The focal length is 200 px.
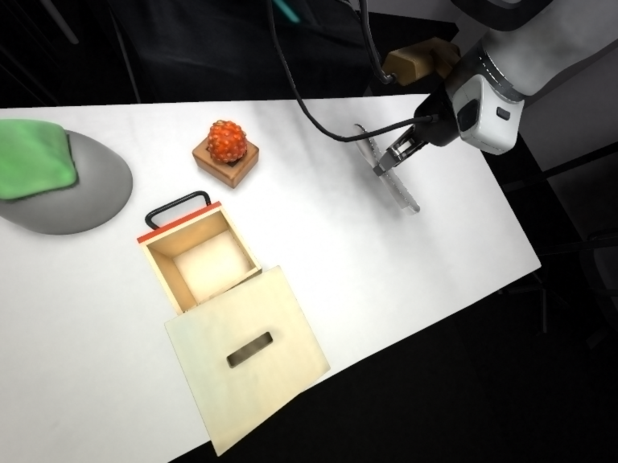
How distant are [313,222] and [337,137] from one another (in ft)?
0.587

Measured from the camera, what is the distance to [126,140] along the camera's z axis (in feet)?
1.241

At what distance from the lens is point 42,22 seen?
1068 millimetres

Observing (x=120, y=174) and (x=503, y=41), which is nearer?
(x=503, y=41)

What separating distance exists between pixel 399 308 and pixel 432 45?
0.443 meters

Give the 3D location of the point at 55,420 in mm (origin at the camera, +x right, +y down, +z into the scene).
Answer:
(-326, 243, 263)

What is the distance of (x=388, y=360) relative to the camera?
1141 mm

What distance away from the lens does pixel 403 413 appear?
3.565 feet

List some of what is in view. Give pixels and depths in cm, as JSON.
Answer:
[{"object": "wooden drawer", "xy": [201, 245], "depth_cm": 35.8}, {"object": "grey bowl", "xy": [111, 182], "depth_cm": 31.9}]

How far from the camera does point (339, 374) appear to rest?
41.62 inches

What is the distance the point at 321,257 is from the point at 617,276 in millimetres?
1785

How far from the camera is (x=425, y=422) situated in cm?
110.3

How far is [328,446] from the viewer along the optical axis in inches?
37.81

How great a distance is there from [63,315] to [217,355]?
25.3 cm

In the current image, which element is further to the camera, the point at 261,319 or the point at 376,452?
the point at 376,452

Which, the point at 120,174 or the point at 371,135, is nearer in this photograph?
the point at 371,135

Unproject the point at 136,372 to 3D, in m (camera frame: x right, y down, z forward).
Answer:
(-0.249, 0.204, 0.296)

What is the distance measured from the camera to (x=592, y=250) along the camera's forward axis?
111.6 cm
